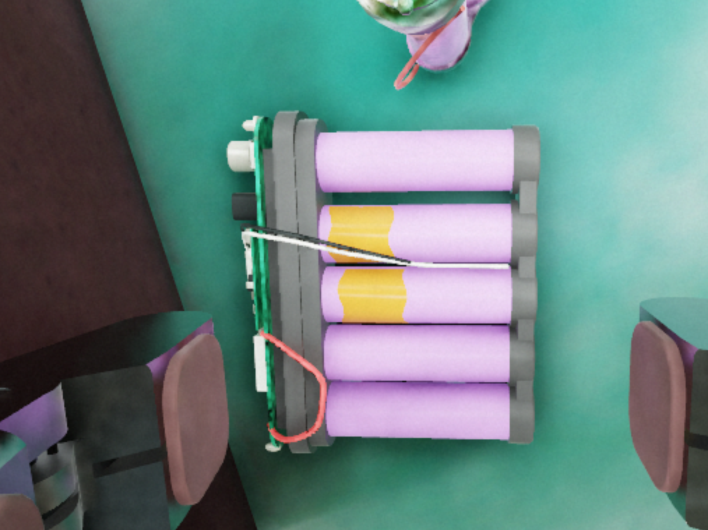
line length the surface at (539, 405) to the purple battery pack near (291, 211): 4 inches
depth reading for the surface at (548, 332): 8 inches
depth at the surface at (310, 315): 8 inches
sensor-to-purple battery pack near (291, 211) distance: 7 inches
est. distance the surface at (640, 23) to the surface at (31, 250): 7 inches
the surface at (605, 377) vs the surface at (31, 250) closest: the surface at (31, 250)
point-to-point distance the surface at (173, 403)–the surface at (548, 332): 5 inches
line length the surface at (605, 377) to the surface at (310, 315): 4 inches
